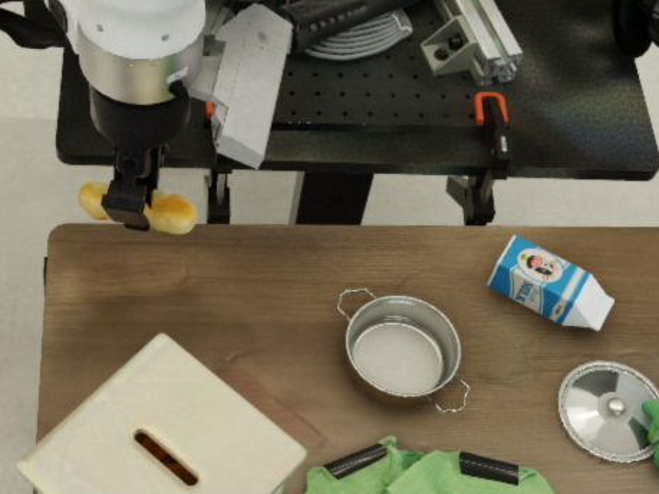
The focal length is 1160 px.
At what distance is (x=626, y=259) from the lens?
3.668ft

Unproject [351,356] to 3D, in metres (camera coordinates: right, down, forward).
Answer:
(0.018, 0.093, 0.983)

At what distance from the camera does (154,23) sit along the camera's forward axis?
750 millimetres

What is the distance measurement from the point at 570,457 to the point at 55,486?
1.442ft

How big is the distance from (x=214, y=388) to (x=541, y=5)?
0.650 meters

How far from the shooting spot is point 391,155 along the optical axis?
3.763 feet

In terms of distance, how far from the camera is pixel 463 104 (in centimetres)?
118.0

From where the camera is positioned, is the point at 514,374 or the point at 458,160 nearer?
the point at 514,374

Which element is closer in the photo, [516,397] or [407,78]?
[516,397]

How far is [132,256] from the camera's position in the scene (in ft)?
3.435

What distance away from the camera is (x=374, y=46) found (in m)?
1.196

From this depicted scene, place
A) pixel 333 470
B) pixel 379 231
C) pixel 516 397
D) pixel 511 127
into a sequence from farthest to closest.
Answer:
pixel 511 127 > pixel 379 231 > pixel 516 397 > pixel 333 470

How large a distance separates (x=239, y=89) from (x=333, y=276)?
0.285 metres

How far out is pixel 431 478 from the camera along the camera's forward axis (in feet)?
3.112

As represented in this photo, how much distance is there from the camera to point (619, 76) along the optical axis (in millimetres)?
1246

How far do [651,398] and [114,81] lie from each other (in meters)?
0.549

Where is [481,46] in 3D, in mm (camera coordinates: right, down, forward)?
(150, -198, 1172)
